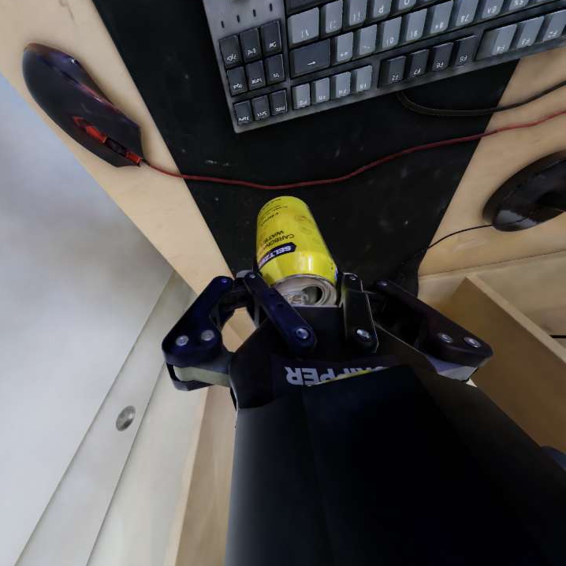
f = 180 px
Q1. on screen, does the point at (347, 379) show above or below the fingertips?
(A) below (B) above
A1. (A)

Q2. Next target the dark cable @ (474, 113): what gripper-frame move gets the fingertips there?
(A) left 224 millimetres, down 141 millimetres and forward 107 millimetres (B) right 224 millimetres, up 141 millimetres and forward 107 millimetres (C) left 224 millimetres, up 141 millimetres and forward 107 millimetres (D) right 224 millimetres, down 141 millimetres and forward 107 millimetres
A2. (B)

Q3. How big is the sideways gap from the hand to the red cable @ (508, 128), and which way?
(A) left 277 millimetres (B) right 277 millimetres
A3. (B)

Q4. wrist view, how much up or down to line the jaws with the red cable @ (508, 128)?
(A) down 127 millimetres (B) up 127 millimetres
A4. (B)

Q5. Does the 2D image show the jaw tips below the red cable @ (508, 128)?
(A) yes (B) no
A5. (A)

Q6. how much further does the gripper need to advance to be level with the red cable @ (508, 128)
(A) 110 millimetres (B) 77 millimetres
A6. (A)

